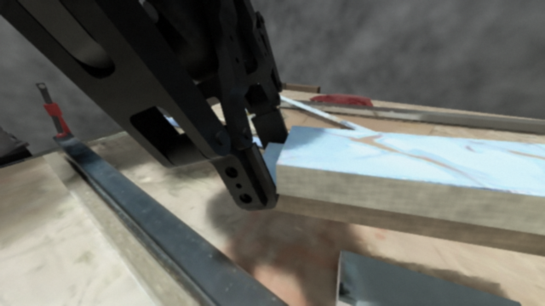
Q: What is the Euclidean distance between the marbled block at (487, 198) and the long dark bar at (237, 284)? Tell me briefly.
A: ~0.178 metres
Q: Estimate how far from the lens the marbled block at (487, 198) is. Tell me briefly.
A: Close to 0.074 metres.
Q: the red clamp at (64, 128) or the long dark bar at (237, 284) nearer to camera
Tell me briefly.
A: Should be the long dark bar.
Q: distance from camera to the long whitish strip at (347, 122)? Tell me briefly.
A: Roughly 0.530 metres.
Q: Let me know the depth of point (346, 98). Tell me briefly.
A: Somewhere near 0.711 metres.
Q: Where along the depth axis is point (108, 187), counting from the camera? Tell me briefly.
A: Depth: 0.289 metres.
Q: Does the camera see point (278, 176) at a greater distance than point (196, 256)? True or false?
A: False
Q: Please tell me the depth of point (424, 147) as seen from the camera. Tell me briefly.
A: Somewhere near 0.102 metres.
